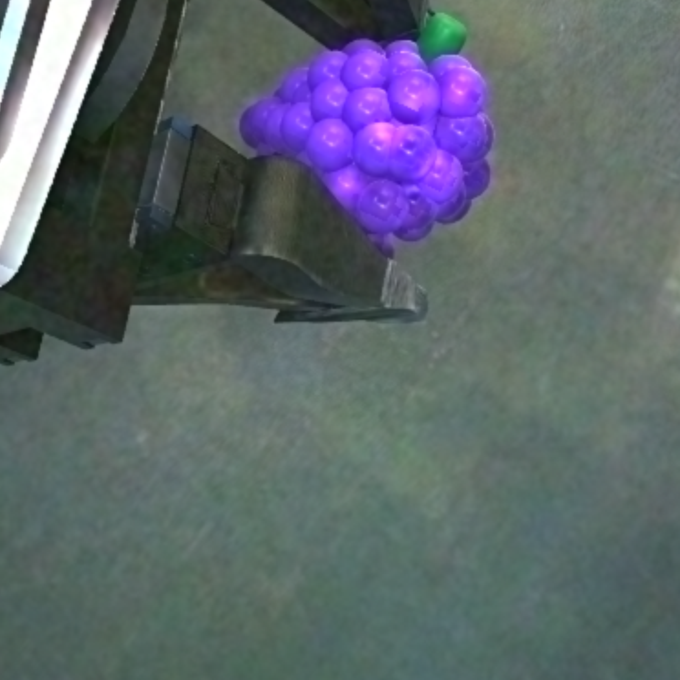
Of the two, the point at column 439, row 370 and the point at column 28, row 209, which one is farther back?
Answer:
The point at column 439, row 370.
What's the distance to the point at column 63, row 434 from the camera position?
Answer:
39.1 cm.
Any idea how far the point at column 439, row 370 is from the point at column 551, row 525?
Answer:
7.5 cm.
Give me the depth of the point at column 551, row 525.
Answer:
36.1 cm.
